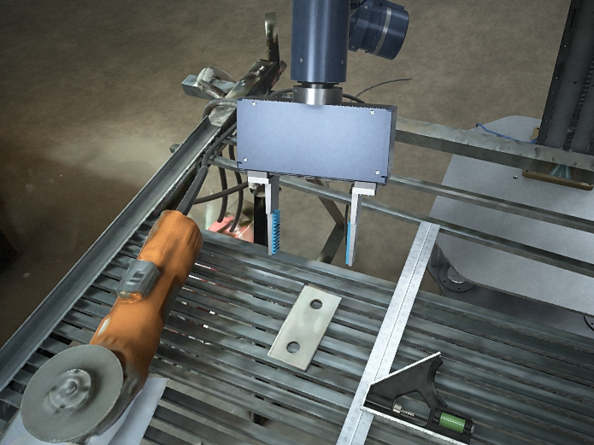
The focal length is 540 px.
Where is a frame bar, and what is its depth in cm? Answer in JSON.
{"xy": [261, 71], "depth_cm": 99.6}
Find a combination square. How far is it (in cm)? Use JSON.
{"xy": [367, 398], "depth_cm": 55.0}
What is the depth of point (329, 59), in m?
0.522
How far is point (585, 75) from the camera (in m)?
1.176
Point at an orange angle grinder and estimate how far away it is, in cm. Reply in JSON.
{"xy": [73, 403], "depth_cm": 49.8}
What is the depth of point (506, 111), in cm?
218.0
